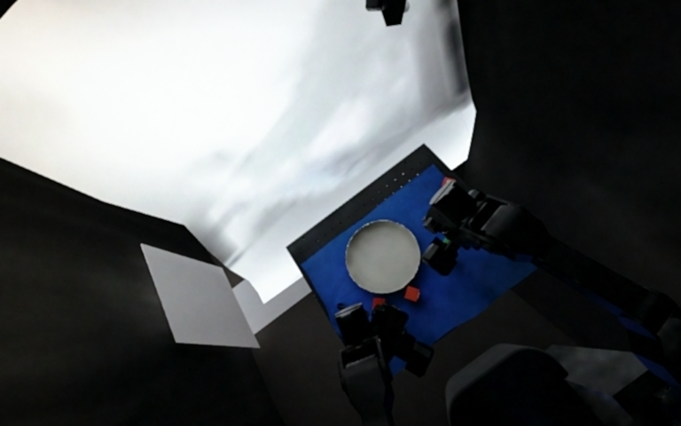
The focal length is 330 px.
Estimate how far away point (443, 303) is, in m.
0.810
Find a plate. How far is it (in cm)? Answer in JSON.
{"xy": [392, 252], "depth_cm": 88.4}
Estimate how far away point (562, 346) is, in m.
1.216
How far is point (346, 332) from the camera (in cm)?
58.2
